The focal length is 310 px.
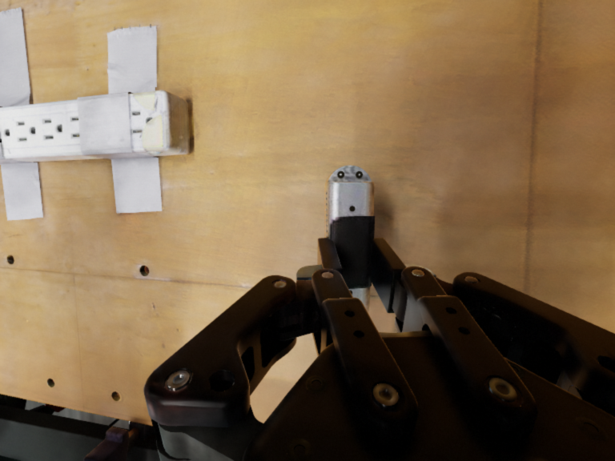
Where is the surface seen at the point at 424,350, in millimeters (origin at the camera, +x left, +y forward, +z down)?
(-32, 85, 33)

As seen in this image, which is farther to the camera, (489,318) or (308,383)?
(489,318)

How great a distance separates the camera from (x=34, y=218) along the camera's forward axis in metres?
0.299

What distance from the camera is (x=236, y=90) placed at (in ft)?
0.777

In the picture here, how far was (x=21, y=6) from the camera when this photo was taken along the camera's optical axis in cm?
27.6

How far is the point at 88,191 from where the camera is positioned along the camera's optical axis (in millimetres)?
280

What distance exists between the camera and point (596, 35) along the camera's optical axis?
181 millimetres

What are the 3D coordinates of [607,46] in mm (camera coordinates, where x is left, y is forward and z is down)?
(-175, 180, -107)

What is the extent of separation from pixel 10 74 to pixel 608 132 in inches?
18.62

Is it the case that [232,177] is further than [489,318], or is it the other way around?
[232,177]

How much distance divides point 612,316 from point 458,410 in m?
0.203

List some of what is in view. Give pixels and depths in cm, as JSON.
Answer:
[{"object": "duct tape", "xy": [131, 62], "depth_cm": 25.4}, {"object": "white power strip", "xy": [58, 120], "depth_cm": 24.5}]

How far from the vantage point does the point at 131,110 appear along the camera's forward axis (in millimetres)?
228

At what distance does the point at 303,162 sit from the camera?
0.756 feet

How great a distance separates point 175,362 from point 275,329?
44mm

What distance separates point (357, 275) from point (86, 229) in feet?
0.866

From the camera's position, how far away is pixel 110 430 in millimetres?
270
